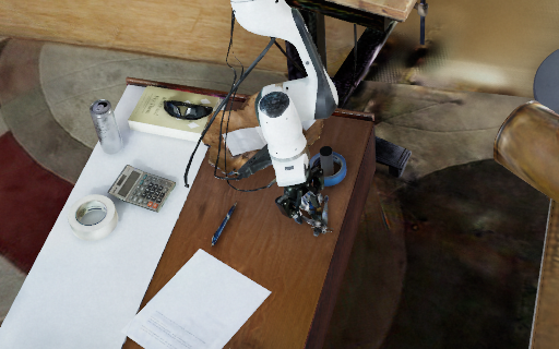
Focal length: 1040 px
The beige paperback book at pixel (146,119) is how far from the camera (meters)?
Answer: The beige paperback book at pixel (146,119) sits about 2.71 metres away.
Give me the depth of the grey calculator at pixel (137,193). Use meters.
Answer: Looks like 2.57 metres.
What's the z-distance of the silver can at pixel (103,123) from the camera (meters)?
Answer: Its depth is about 2.59 metres.
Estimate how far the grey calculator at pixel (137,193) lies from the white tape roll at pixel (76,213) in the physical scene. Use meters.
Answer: ~0.15 metres
